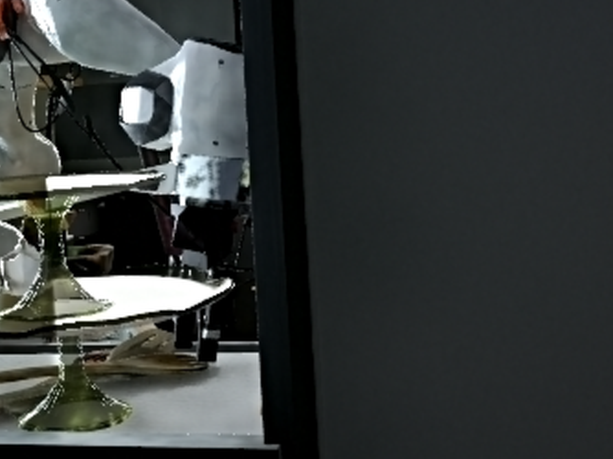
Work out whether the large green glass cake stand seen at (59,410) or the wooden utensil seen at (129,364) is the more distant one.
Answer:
the wooden utensil
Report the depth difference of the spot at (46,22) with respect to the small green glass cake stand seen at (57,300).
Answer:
roughly 42 cm
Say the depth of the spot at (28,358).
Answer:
roughly 123 cm
